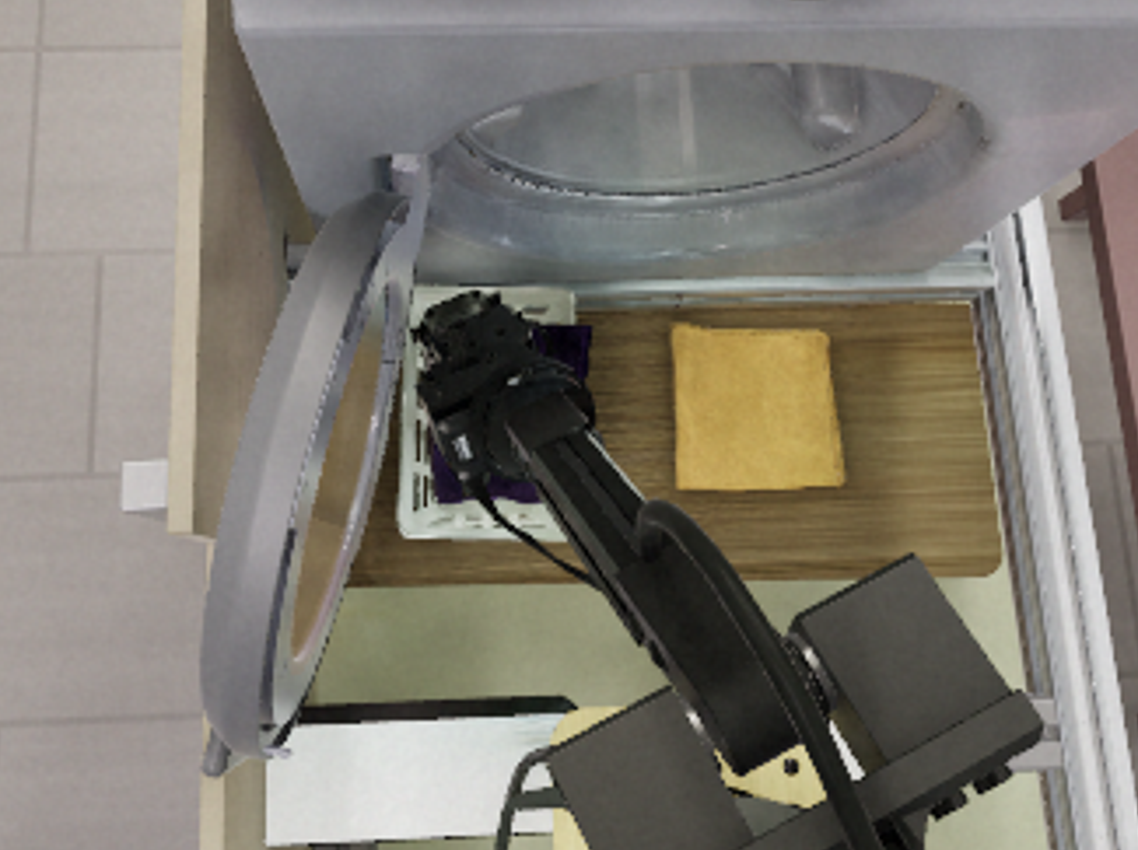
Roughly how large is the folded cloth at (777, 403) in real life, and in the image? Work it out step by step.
Real size ≈ 10.2 cm
Endpoints: (675, 408), (836, 401)
Apparent size = √((836 - 675)² + (408 - 401)²) = 161 px
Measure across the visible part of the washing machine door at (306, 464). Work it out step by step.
Real size ≈ 23.4 cm
Endpoints: (230, 769), (375, 189)
Apparent size = √((375 - 230)² + (769 - 189)²) = 598 px
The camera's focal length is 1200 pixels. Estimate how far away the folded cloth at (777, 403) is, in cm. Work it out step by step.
Depth = focal length · real size / apparent size = 1200 · 10.2 / 161 = 76.0 cm
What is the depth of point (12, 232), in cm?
164.5
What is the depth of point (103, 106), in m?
1.70
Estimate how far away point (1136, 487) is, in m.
0.90
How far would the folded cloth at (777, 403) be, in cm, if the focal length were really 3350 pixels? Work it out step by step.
Depth = focal length · real size / apparent size = 3350 · 10.2 / 161 = 212.2 cm
